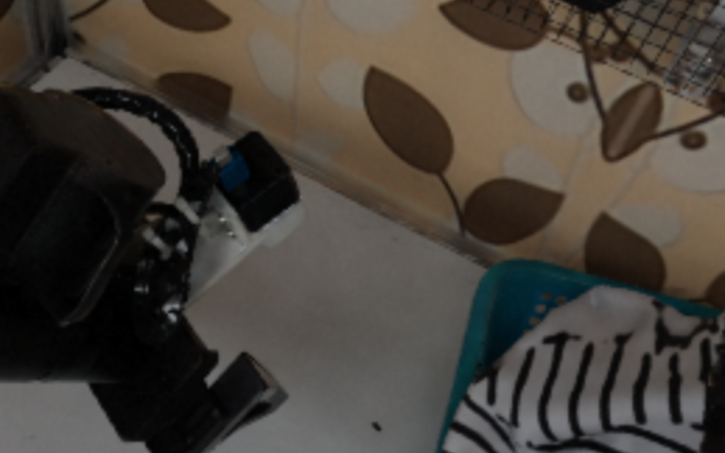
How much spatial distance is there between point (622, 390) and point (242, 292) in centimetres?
33.3

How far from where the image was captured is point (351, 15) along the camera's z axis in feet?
2.555

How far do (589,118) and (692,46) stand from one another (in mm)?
245

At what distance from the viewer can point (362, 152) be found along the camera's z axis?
0.868 metres

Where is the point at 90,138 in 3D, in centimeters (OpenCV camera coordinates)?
(-9.9, -3.3, 30.5)

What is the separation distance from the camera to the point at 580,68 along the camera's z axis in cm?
71.4

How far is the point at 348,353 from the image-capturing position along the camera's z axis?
0.738 meters

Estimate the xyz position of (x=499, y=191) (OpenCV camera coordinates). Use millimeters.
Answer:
(115, -28, 820)

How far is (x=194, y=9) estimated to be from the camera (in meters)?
0.860

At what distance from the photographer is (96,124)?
32.1 centimetres

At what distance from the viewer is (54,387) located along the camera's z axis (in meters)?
0.663

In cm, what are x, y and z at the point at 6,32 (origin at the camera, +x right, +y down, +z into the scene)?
(-39.5, -21.9, 93.0)

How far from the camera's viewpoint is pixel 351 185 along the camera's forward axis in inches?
35.53

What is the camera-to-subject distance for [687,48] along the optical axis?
0.486 metres
